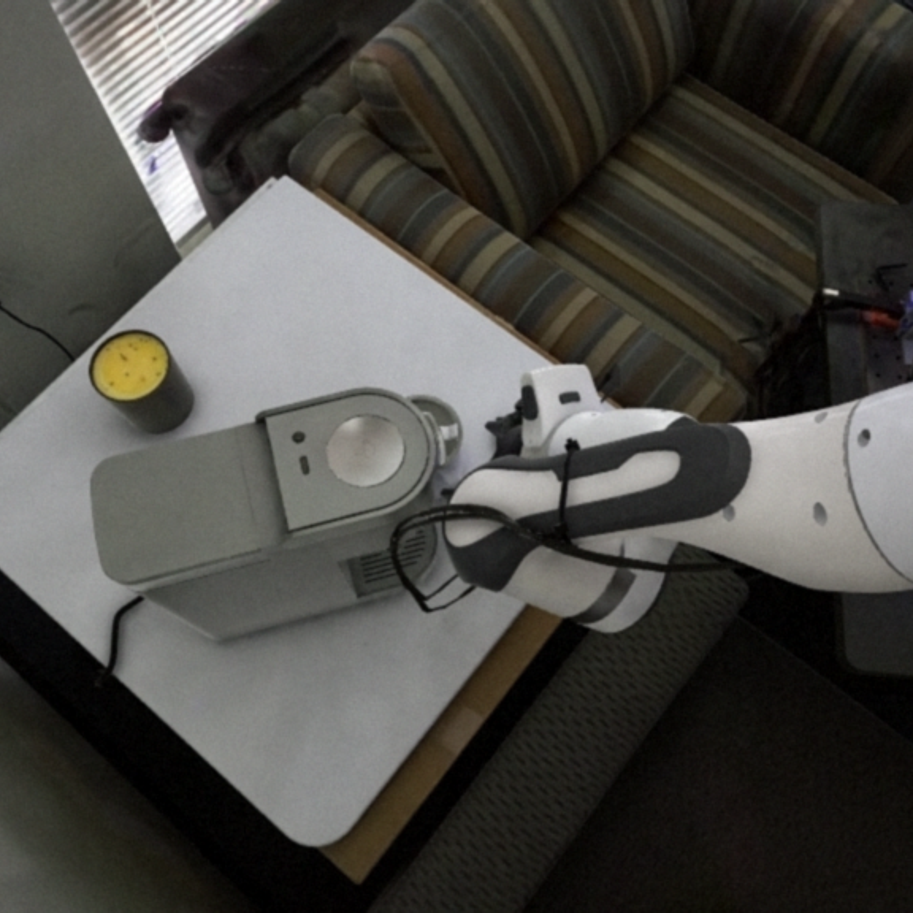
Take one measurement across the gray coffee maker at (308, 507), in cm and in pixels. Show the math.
Actual span ~ 27.0 cm
Opposite edges: (99, 563), (434, 474)
Span in pixels = sqrt((434 - 99)**2 + (563 - 474)**2) = 347 px
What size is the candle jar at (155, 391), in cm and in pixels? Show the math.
Actual span ~ 12.9 cm
Opposite edges: (104, 340), (185, 421)
Span in pixels = sqrt((185 - 104)**2 + (421 - 340)**2) = 115 px
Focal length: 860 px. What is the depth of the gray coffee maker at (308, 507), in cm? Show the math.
Depth = focal length * actual span / span in pixels = 860 * 27.0 / 347 = 66.9 cm
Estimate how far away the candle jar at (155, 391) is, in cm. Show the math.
Depth = focal length * actual span / span in pixels = 860 * 12.9 / 115 = 96.5 cm
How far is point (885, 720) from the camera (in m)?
1.57
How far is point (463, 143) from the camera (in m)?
1.23
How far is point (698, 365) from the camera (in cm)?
112.6
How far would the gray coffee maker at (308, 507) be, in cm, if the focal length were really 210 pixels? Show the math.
Depth = focal length * actual span / span in pixels = 210 * 27.0 / 347 = 16.3 cm
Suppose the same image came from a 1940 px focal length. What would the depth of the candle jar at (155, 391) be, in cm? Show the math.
Depth = focal length * actual span / span in pixels = 1940 * 12.9 / 115 = 217.6 cm
